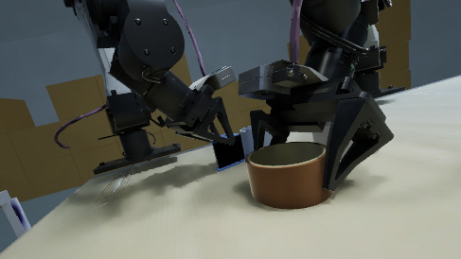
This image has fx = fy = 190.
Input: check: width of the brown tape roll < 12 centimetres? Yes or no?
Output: Yes
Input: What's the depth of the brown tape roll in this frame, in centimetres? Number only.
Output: 17.9
